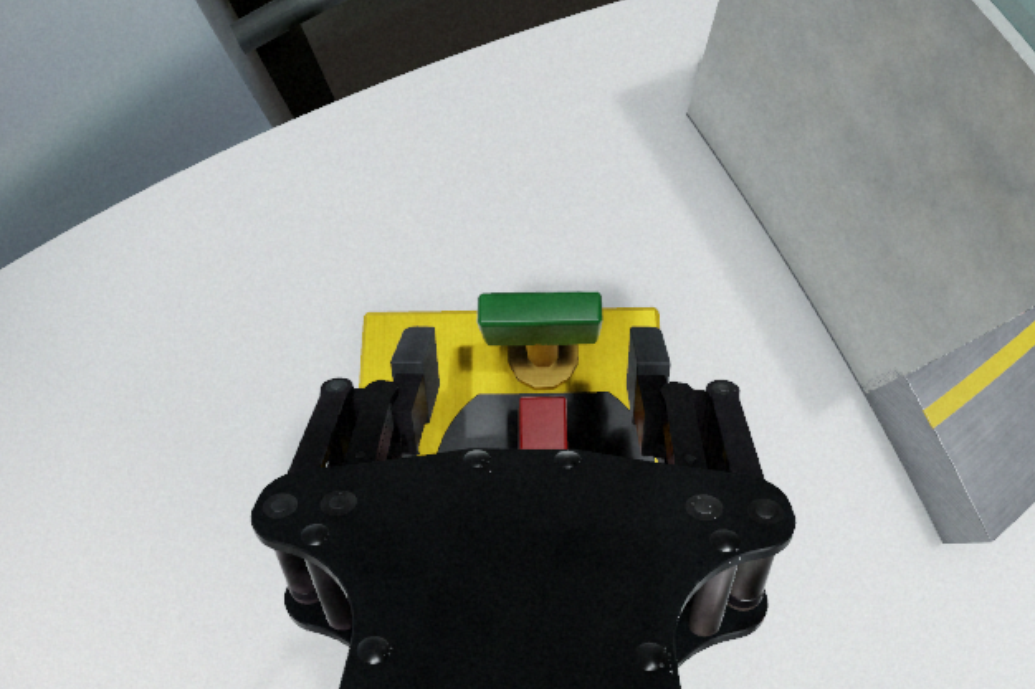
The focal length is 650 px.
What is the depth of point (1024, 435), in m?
0.204
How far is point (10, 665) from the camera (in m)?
0.195
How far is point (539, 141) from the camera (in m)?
0.294
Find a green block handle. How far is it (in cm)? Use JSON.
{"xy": [543, 354], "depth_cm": 20.3}
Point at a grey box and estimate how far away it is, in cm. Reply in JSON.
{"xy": [870, 27], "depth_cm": 16.1}
